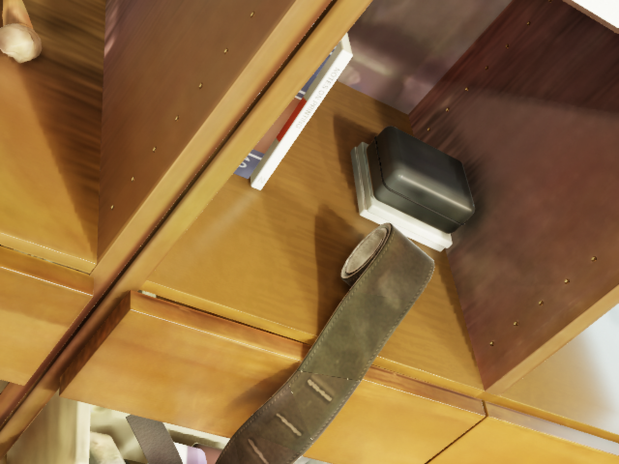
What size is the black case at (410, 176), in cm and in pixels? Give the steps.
Physical size ≈ 11.8 cm
Endpoints: (366, 153), (474, 209)
Size in the image = √((474 - 366)² + (209 - 153)²) = 122 px
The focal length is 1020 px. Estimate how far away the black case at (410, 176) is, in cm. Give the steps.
Depth = focal length · physical size / size in the image = 1020 · 11.8 / 122 = 98.7 cm
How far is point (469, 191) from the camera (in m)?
1.00
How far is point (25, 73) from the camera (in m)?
0.82
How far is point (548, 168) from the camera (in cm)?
93.5
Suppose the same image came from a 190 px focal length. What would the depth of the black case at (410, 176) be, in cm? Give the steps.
Depth = focal length · physical size / size in the image = 190 · 11.8 / 122 = 18.4 cm
